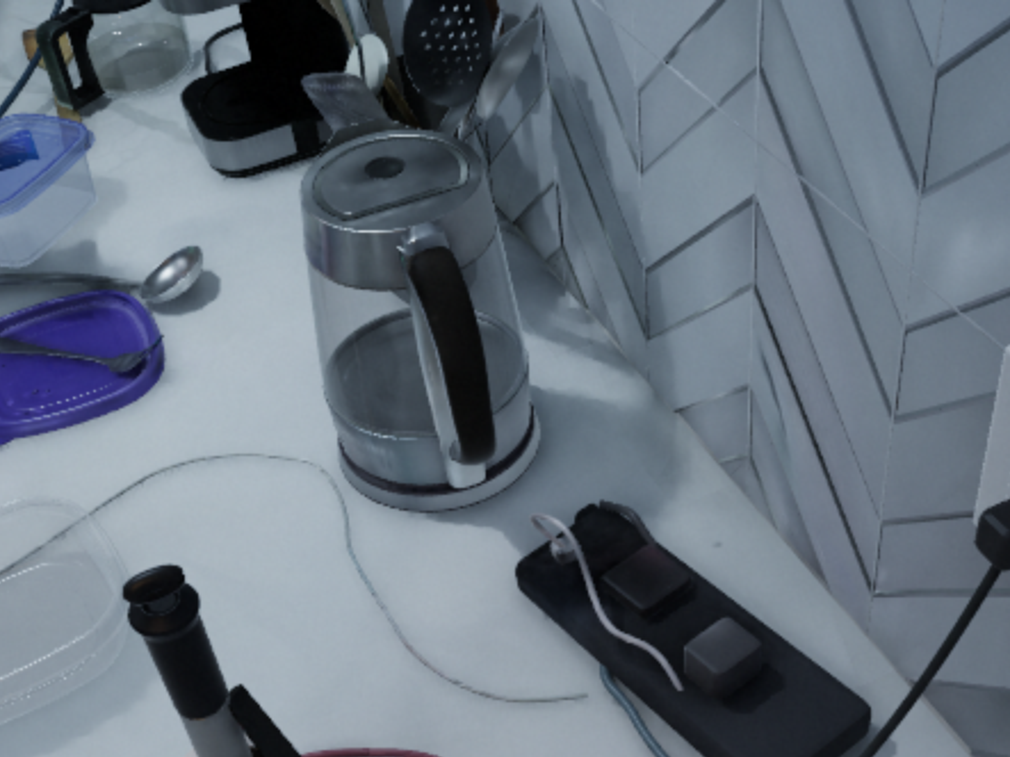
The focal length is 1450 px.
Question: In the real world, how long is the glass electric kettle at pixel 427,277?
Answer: It's 25.9cm long.

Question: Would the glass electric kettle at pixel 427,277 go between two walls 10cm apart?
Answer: nope

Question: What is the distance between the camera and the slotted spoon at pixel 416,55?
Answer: 95.5cm or so.

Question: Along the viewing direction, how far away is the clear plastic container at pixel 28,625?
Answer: Depth: 103.7cm.

